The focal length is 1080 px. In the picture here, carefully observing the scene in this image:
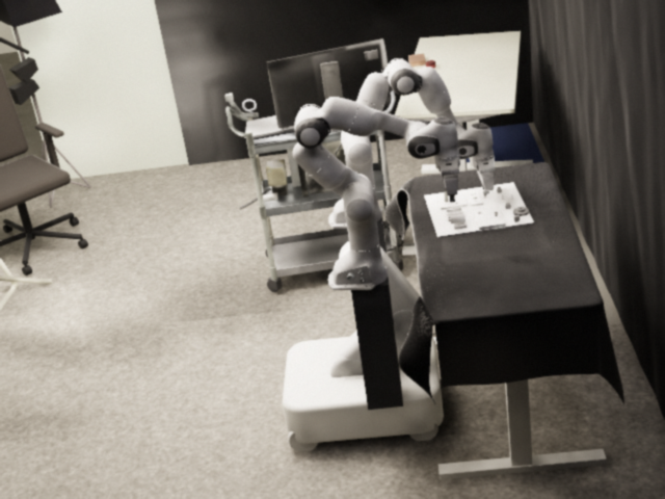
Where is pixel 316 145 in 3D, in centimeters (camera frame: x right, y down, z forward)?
(-5.5, -35.7, 370.3)

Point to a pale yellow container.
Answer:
[275, 175]

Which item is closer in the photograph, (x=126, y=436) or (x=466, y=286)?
(x=466, y=286)

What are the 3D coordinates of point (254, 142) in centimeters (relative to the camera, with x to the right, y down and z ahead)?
(-38.1, -51.8, 526.3)

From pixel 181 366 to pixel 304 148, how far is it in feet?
5.75

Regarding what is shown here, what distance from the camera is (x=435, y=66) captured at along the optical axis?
590.7 cm

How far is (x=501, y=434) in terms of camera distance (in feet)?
14.42

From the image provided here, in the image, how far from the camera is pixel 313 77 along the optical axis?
204.22 inches

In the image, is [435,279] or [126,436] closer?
[435,279]

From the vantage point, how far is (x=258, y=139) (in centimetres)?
529.1

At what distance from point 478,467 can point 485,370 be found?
56.3 centimetres

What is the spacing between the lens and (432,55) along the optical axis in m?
6.10

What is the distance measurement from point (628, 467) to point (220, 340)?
81.82 inches

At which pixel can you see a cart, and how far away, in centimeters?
(315, 195), 554.4 centimeters

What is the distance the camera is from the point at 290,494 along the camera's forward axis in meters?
4.24

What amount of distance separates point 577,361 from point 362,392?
3.151ft

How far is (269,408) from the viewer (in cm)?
475.6

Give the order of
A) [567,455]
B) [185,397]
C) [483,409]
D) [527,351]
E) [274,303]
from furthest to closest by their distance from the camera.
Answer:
1. [274,303]
2. [185,397]
3. [483,409]
4. [567,455]
5. [527,351]

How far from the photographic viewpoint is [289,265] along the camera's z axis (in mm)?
5658
